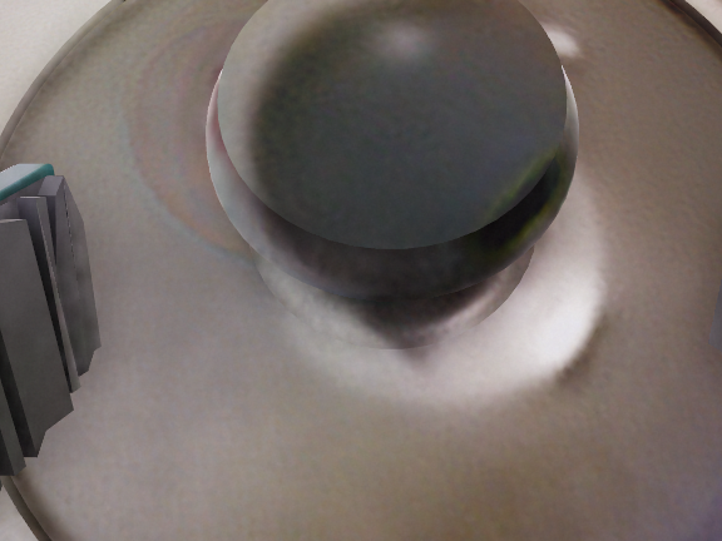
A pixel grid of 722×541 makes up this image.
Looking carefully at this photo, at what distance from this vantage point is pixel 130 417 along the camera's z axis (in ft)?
0.372

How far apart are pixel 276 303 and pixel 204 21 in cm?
6.6

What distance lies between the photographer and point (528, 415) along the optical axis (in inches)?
4.31

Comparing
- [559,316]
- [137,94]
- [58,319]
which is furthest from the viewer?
[137,94]

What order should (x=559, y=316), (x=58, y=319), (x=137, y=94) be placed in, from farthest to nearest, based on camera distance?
(x=137, y=94), (x=559, y=316), (x=58, y=319)

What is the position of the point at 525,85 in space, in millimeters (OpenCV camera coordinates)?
(22, -25, 89)

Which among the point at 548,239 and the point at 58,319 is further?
the point at 548,239

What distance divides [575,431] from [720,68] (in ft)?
0.269

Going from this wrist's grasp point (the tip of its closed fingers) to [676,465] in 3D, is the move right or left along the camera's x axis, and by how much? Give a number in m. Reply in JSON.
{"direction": "right", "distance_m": 0.045}

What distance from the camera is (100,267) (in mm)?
123

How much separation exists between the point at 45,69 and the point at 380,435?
0.102 metres

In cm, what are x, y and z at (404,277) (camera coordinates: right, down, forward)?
(0.6, 0.1, 8.6)

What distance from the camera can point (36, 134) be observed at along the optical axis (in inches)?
5.38

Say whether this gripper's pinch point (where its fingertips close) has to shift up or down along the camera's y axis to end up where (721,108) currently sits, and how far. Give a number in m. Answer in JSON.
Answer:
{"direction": "up", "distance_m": 0.031}

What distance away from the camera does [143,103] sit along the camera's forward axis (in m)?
0.136

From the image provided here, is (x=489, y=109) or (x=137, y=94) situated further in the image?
(x=137, y=94)

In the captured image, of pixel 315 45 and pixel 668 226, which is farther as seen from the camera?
pixel 668 226

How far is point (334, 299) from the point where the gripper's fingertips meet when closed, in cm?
3.3

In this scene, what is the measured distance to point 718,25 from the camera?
138mm

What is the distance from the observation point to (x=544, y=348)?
0.113 meters

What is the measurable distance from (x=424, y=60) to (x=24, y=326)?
0.058 m

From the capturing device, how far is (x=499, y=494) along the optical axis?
0.348 ft

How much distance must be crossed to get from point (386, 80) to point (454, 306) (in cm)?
4.0

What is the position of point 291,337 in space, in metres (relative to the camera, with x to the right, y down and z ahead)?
(-0.012, 0.011, 0.115)

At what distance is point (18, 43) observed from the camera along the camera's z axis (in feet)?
0.484

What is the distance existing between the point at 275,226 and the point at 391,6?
0.035 m

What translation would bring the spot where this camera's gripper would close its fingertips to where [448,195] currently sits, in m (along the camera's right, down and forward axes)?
(0.005, -0.008, 0.002)
